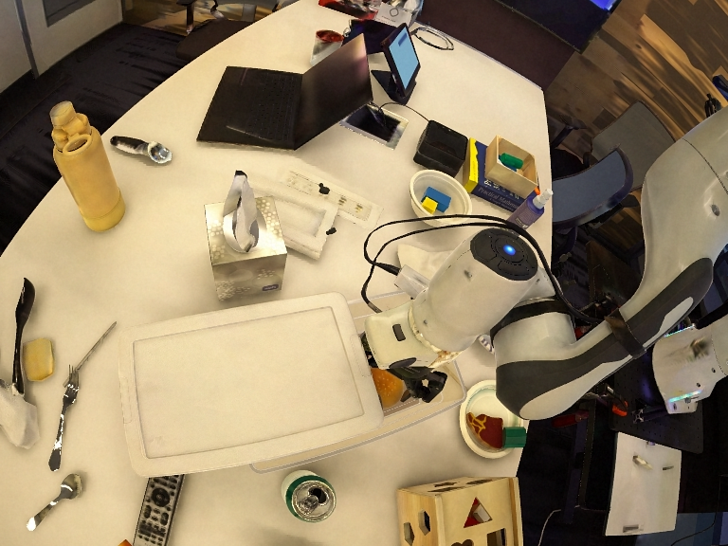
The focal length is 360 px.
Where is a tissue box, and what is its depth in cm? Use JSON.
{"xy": [262, 263], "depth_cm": 50.9}
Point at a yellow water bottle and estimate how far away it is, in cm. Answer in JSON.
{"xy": [79, 168], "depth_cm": 41.9}
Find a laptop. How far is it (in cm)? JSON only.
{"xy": [286, 103], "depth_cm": 83.9}
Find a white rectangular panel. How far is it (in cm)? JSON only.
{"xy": [652, 470], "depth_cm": 47.8}
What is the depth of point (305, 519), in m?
0.361
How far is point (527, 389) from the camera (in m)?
0.303
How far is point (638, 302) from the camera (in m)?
0.245
